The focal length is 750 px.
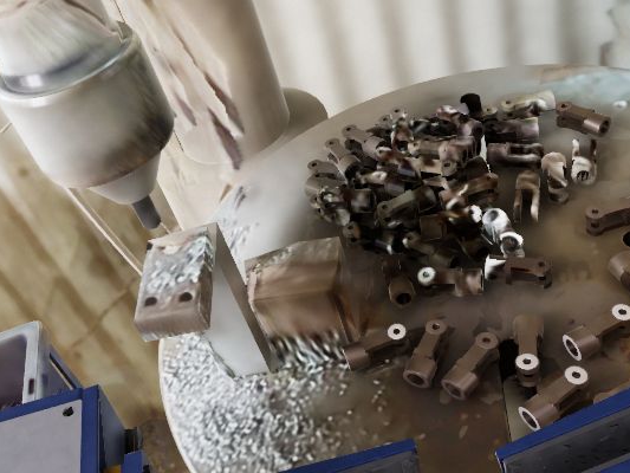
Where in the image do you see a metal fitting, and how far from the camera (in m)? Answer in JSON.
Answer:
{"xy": [349, 172], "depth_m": 0.466}

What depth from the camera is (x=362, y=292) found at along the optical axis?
412mm

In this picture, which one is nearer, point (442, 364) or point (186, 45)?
point (442, 364)

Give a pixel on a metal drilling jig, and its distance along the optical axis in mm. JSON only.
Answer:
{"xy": [316, 282], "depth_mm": 355}

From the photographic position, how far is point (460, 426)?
0.338m

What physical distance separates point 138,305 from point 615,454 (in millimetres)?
183

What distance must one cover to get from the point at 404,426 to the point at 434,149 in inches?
6.27

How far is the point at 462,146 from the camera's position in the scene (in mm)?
420

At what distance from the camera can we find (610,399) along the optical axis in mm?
237

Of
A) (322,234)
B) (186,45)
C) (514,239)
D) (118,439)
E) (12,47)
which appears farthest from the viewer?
(186,45)

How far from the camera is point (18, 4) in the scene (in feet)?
0.741

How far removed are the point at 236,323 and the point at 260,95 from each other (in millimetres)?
239

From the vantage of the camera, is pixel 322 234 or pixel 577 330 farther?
pixel 322 234

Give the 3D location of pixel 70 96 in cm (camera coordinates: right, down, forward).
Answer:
(-7.7, -4.4, 23.7)

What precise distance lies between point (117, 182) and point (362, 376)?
164mm

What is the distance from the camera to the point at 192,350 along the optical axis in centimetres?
41.2

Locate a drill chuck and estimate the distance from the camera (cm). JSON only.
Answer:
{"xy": [119, 104], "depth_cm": 24.7}

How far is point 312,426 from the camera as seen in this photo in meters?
0.358

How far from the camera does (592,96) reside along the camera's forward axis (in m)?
0.487

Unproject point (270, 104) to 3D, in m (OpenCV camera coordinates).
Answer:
(-0.033, -0.098, 0.561)
